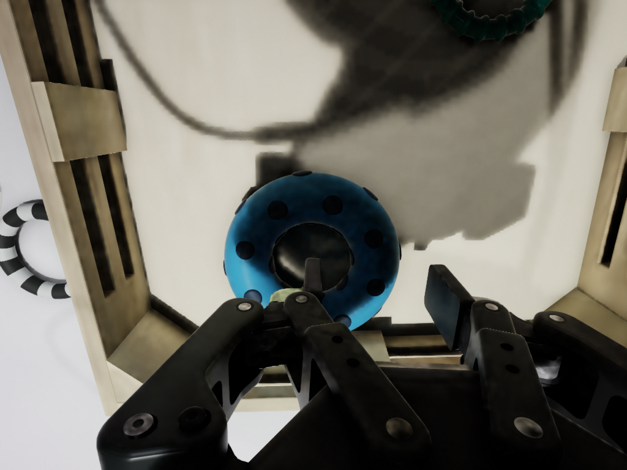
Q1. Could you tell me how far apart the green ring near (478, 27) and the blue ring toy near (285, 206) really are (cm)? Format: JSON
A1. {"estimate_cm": 12.2}

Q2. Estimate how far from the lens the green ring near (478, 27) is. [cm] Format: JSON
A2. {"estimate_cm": 16.3}

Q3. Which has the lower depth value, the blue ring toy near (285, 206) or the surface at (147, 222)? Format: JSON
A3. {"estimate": "blue ring toy near (285, 206)"}

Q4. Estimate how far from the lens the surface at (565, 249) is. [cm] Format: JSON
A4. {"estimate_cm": 20.8}

